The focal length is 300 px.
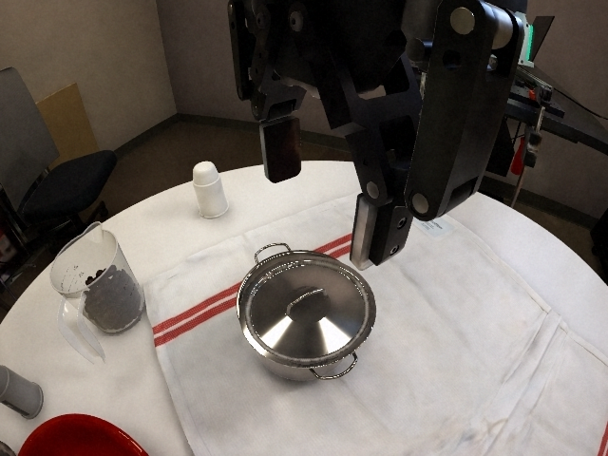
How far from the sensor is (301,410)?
0.709 feet

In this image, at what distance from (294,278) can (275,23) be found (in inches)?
7.19

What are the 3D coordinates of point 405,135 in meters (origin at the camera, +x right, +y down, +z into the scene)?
(0.034, -0.031, 0.094)

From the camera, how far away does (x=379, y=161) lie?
84mm

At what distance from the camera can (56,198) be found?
3.092 ft

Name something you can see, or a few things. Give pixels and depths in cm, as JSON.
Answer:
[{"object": "clear plastic jug", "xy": [114, 314], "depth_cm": 24.3}, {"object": "grey small cylinder", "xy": [13, 389], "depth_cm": 16.0}, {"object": "steel pot", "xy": [275, 257], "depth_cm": 25.1}, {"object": "white small bottle", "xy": [208, 180], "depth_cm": 36.2}]

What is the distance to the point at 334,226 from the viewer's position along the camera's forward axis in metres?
0.38

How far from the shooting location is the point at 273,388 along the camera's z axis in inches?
9.08

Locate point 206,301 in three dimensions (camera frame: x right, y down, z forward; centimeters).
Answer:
(-10.3, 7.8, 29.8)

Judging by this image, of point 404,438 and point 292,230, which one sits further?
point 292,230

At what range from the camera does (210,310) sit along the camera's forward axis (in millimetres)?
289

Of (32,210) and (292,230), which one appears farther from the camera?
(32,210)

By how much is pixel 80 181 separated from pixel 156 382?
3.866 feet

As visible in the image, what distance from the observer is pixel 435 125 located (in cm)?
6.1

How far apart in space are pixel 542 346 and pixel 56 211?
142.6 centimetres

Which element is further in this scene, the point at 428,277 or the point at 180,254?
the point at 180,254

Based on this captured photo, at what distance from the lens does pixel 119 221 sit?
0.40 m

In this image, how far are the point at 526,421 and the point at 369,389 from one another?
0.16 m
